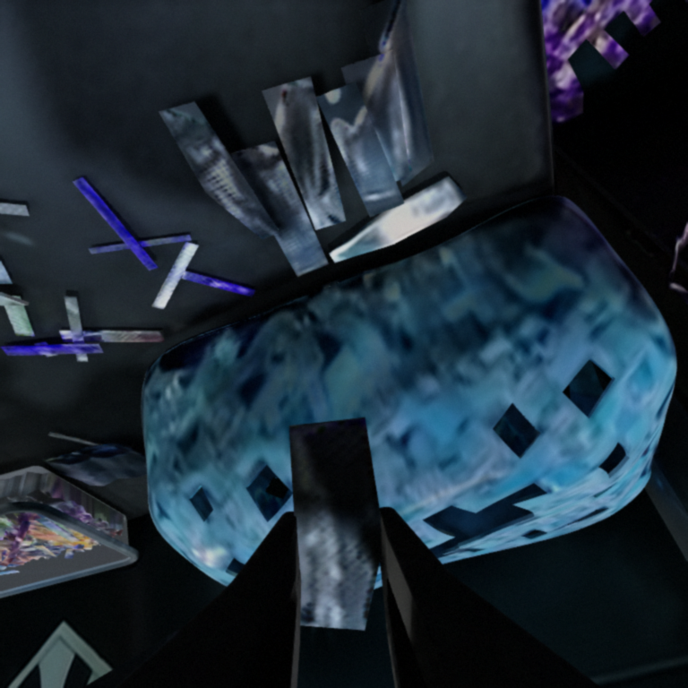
[request] The spot at pixel (254,594) is it farther from camera than the blue-violet strip @ (116,222)? True or false?
[reply] False.
[request] What's the range from the camera to the spot at pixel (40,200)?
[reply] Roughly 6.9 inches from the viewpoint.
[request] Does the spot at pixel (459,606) or the spot at pixel (683,426) sit farther from the camera?
[reply] The more distant is the spot at pixel (683,426).
[request] I need the actual distance from the blue-violet strip @ (116,222) to the spot at pixel (254,594), not the on-screen one.
[reply] approx 6.1 inches
